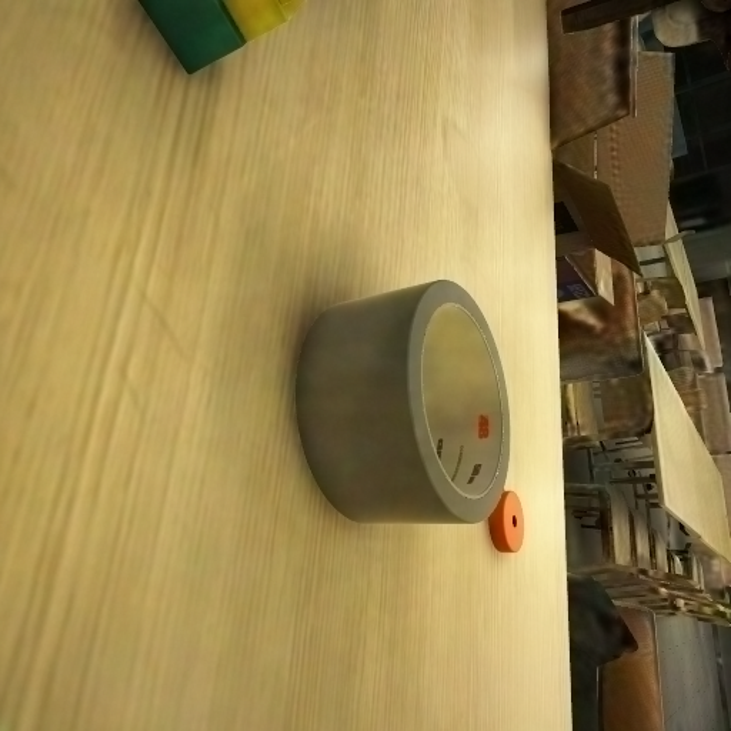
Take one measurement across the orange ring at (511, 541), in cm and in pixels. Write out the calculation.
Physical span ≈ 3.5 cm
Edges: (506, 491), (506, 552)
Apparent span = 552 - 491 = 61 px
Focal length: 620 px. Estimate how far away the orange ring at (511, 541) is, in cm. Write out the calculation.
Depth = focal length × physical span / apparent span = 620 × 3.5 / 61 = 35.6 cm
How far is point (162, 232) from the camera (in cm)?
18.7
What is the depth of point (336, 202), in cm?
27.3
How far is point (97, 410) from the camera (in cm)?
16.1
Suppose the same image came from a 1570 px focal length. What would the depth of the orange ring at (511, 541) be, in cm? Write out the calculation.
Depth = focal length × physical span / apparent span = 1570 × 3.5 / 61 = 90.1 cm
